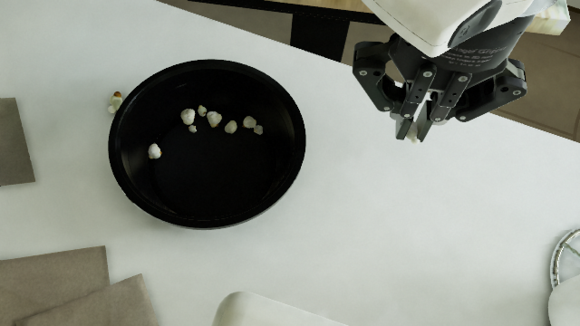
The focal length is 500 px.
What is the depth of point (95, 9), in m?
0.606
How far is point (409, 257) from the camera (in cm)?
48.1
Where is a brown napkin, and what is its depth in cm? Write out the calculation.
Pixel: (66, 275)
Edges: (48, 253), (56, 307)
Size in the image = √((56 - 48)² + (307 - 253)²) = 55 px
Physical size ≈ 5.1 cm
Distance from the camera = focal length · physical size / size in the image = 500 · 5.1 / 55 = 46.4 cm
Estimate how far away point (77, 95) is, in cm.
54.5
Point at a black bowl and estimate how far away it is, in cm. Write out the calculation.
Pixel: (198, 187)
Edges: (108, 144), (306, 144)
Size in the image = 306 - 108 = 198 px
Physical size ≈ 18.0 cm
Distance from the camera = focal length · physical size / size in the image = 500 · 18.0 / 198 = 45.5 cm
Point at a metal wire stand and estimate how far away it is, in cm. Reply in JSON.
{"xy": [553, 272], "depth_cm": 47.6}
